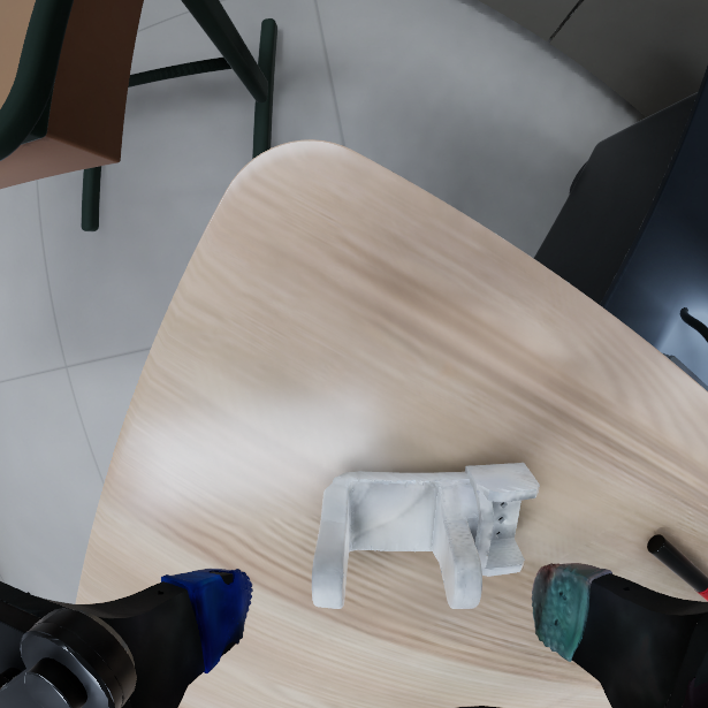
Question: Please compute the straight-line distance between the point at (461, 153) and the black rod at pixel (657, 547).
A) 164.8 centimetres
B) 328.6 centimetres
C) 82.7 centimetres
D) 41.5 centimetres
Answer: C

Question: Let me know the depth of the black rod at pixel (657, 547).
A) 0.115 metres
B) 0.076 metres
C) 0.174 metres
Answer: C

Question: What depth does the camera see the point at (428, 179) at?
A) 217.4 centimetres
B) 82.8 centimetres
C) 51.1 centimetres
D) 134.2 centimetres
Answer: B

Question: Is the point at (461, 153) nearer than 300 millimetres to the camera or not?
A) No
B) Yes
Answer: A

